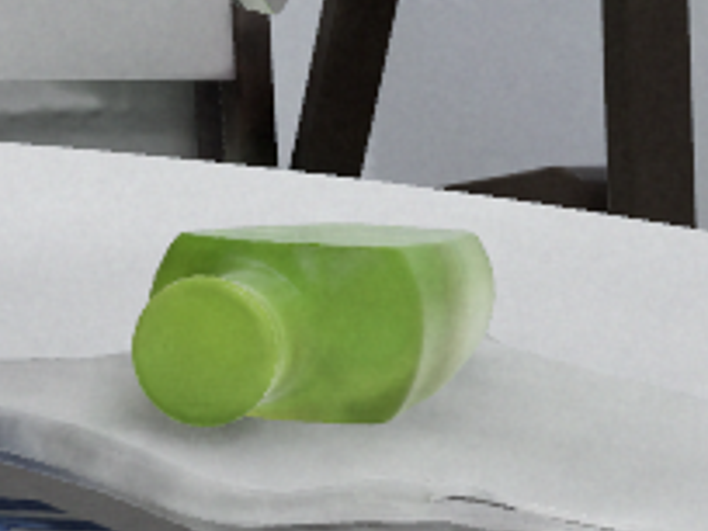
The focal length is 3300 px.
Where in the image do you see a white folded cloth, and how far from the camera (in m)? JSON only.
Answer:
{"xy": [650, 522], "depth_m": 0.441}

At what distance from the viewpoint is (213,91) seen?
1865 mm

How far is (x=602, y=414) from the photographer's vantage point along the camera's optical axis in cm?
52.3

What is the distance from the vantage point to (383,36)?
177.1 centimetres

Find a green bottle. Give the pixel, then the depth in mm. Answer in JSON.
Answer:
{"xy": [310, 282], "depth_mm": 489}

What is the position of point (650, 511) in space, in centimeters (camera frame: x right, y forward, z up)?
(4.1, 46.0, -3.4)

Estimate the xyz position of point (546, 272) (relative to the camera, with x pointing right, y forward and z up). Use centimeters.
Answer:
(4.3, 73.9, -0.2)

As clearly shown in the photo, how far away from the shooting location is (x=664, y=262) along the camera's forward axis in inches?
29.82

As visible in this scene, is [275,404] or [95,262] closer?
[275,404]

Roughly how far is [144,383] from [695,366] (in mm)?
207

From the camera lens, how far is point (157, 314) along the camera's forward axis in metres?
0.464

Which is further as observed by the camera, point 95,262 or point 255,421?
point 95,262

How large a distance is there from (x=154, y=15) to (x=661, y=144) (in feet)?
1.331

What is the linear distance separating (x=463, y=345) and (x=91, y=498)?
0.071 meters

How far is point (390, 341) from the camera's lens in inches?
19.47

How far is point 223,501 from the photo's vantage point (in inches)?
16.88

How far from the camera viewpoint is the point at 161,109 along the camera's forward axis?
6.129 feet

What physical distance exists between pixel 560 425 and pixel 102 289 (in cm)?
20.6
